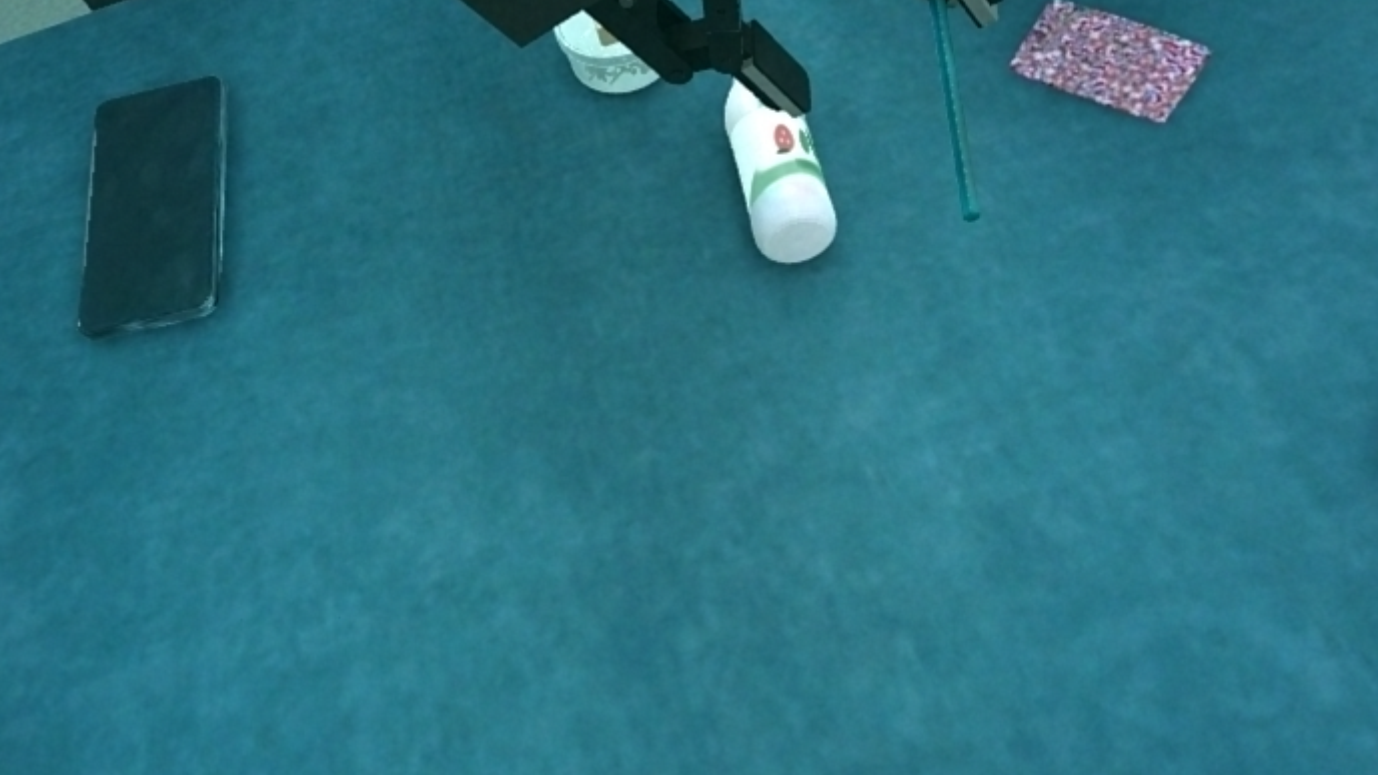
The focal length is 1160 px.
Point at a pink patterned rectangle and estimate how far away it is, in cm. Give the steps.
Location: (1064, 59)
Edges: (1029, 32), (1189, 86)
Apparent size = sqrt((1189 - 1029)**2 + (86 - 32)**2) = 169 px
Actual size ~ 8.6 cm
Distance = focal length * actual size / apparent size = 1160 * 8.6 / 169 = 59.0 cm
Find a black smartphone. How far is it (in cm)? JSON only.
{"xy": [159, 233], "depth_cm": 60.9}
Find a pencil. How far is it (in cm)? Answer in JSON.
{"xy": [944, 33], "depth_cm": 49.6}
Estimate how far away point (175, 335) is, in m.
0.587
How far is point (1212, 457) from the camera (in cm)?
48.8
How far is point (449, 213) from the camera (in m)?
0.603
